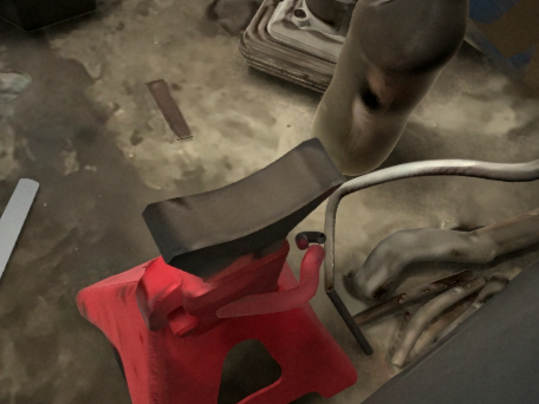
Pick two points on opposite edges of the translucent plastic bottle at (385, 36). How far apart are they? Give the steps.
Actual span ~ 8.1 cm
Endpoints: (352, 14), (440, 73)
Span in pixels = sqrt((440 - 352)**2 + (73 - 14)**2) = 106 px
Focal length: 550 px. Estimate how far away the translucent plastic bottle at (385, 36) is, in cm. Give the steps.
Depth = focal length * actual span / span in pixels = 550 * 8.1 / 106 = 42.0 cm
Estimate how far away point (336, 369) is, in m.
0.460
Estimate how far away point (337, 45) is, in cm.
57.1
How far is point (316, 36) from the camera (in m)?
0.576
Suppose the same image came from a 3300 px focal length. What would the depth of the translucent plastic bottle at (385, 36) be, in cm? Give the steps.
Depth = focal length * actual span / span in pixels = 3300 * 8.1 / 106 = 252.2 cm
